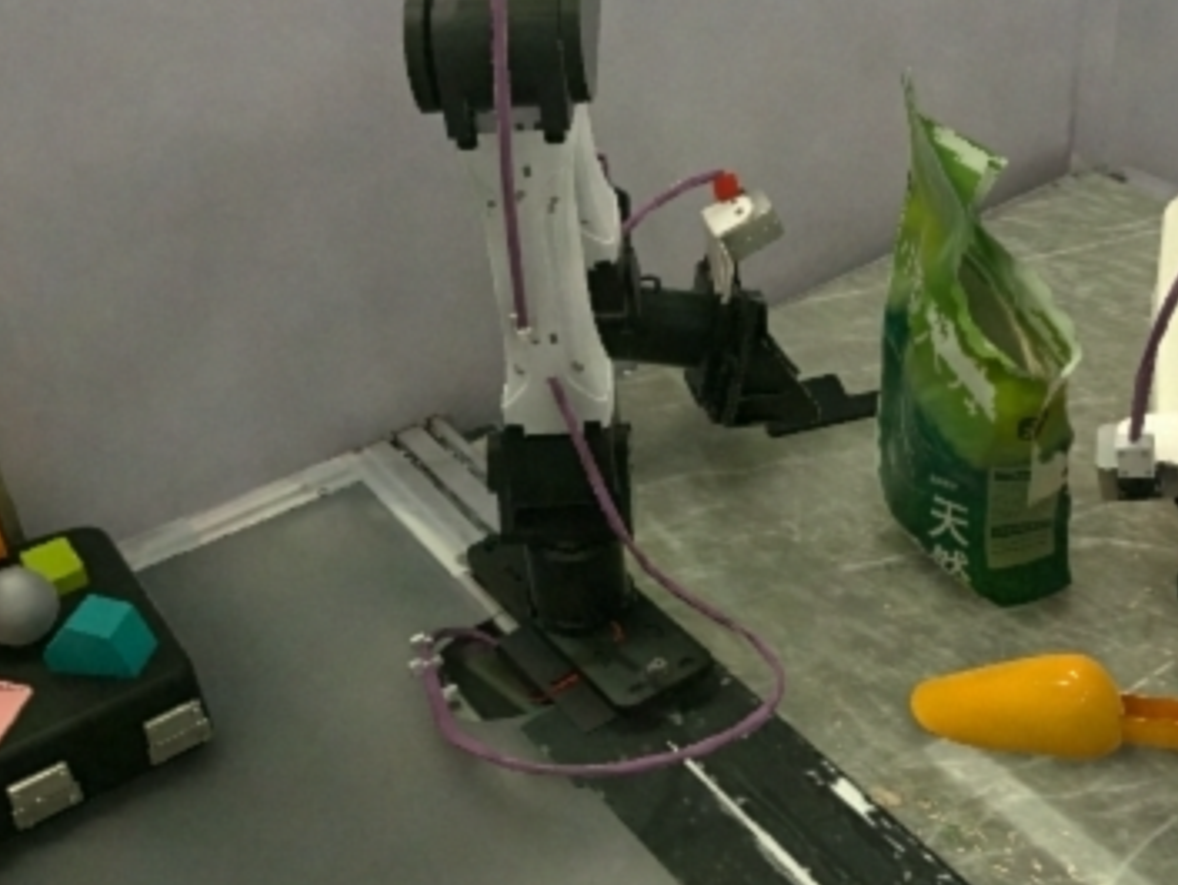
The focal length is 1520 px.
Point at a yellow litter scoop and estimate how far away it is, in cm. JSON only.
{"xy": [1076, 709], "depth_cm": 84.9}
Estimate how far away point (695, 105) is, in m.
1.237
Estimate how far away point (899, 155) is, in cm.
140.3
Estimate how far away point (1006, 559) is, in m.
0.963
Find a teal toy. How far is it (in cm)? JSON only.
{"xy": [108, 626], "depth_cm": 88.4}
